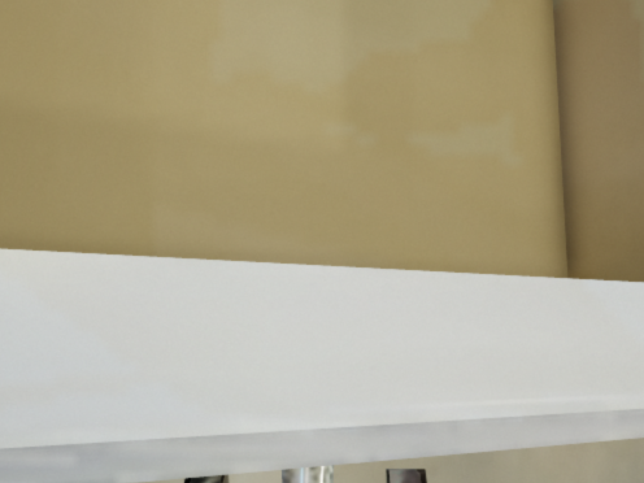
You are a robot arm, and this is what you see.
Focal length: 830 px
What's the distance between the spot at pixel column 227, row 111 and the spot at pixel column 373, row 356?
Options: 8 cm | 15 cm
15 cm
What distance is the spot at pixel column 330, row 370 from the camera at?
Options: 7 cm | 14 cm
7 cm
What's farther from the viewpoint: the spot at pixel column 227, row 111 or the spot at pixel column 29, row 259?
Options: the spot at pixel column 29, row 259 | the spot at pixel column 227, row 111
the spot at pixel column 227, row 111
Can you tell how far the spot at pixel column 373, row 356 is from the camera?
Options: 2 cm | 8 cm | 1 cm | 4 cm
8 cm
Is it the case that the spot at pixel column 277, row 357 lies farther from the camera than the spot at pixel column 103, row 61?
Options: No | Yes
No
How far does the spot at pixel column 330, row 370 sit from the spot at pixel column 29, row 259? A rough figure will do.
3 cm
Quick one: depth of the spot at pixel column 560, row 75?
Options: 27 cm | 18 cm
27 cm
